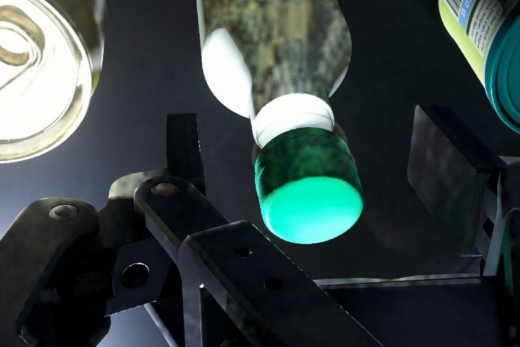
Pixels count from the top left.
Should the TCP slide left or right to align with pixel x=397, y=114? Pixel x=397, y=114? right.
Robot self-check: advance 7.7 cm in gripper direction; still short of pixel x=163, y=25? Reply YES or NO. YES.
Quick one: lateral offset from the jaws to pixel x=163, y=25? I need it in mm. About 37 mm to the left.
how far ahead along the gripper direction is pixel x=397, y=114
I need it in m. 0.16 m in the pointing direction.
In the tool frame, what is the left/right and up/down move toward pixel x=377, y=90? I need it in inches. Move 3 in to the right and 2 in down.
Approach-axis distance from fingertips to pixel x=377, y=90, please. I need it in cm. Around 16 cm forward.
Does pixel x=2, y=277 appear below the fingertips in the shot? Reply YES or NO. YES.
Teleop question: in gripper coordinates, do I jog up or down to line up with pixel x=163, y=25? It's down in the gripper's frame.
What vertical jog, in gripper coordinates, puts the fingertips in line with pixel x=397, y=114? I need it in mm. You'd move 64 mm down.
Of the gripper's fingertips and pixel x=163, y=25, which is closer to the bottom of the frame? The gripper's fingertips are nearer the bottom of the frame than pixel x=163, y=25.
